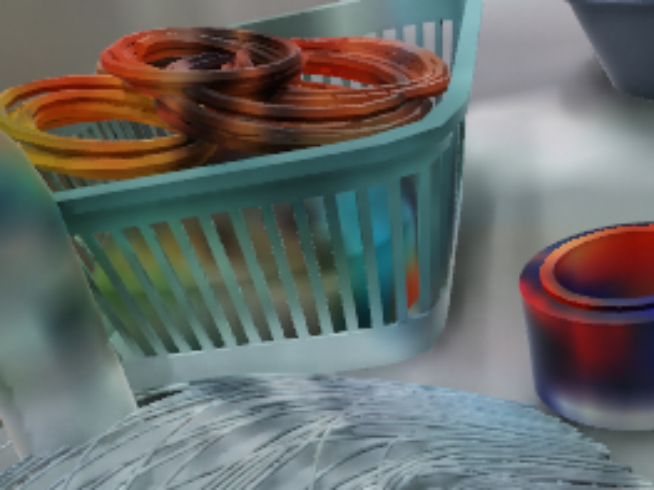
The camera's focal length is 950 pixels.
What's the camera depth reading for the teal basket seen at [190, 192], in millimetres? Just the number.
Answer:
437
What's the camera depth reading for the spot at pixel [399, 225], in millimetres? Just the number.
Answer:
460
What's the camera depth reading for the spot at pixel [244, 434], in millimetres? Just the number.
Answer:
421
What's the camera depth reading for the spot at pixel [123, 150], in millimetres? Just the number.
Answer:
517
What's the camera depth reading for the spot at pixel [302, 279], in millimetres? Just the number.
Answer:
515
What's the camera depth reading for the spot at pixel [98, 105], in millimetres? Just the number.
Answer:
604
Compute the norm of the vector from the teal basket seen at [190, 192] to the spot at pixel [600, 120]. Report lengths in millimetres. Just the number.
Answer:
465
